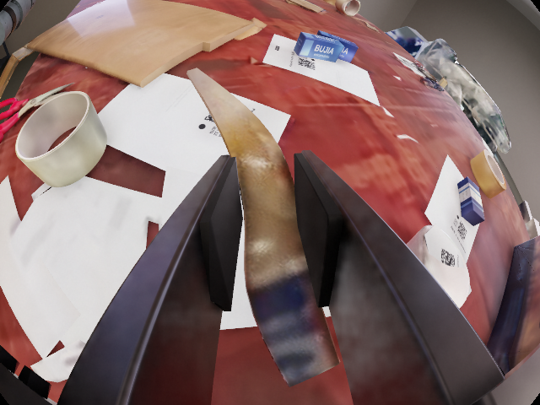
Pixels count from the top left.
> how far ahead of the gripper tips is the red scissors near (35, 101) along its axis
Approximately 13.9 centimetres.
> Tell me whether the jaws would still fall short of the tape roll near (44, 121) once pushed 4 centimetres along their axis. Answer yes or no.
Yes.
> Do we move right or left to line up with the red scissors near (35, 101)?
Left.
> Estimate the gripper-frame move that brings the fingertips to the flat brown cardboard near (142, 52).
17.2 centimetres to the left, 12.2 centimetres up, 22.3 centimetres forward.
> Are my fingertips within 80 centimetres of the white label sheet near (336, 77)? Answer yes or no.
Yes.
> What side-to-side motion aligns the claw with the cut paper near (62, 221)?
18.0 centimetres to the left.
